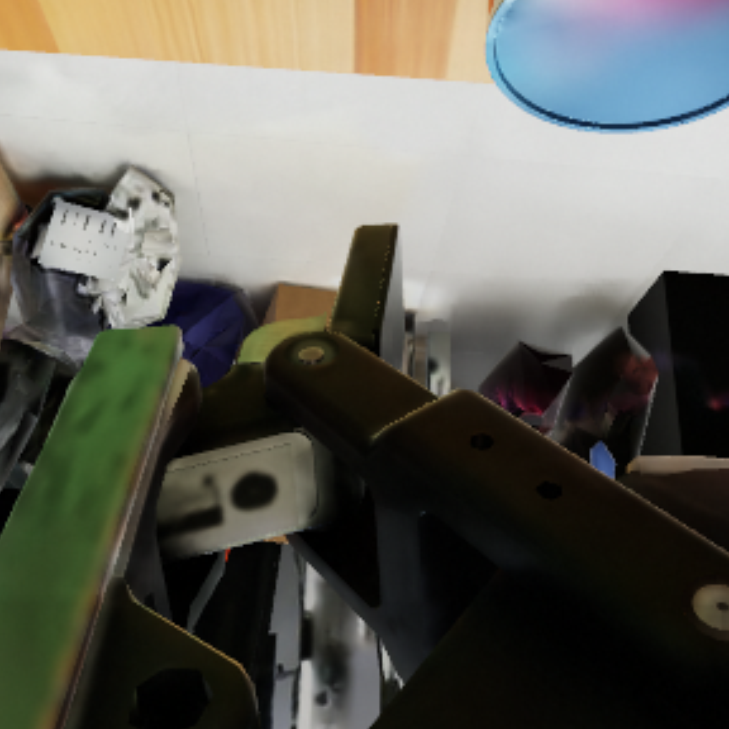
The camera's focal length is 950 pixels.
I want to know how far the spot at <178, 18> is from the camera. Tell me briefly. 274 mm, roughly.
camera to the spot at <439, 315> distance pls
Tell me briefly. About 1940 mm from the camera.
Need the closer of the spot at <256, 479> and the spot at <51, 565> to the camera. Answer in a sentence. Pretty sure it's the spot at <51, 565>.
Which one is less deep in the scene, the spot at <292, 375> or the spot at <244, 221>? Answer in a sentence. The spot at <292, 375> is closer.
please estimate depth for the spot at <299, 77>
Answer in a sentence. The spot at <299, 77> sits about 1217 mm away.
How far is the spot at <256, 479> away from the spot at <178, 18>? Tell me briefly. About 201 mm.
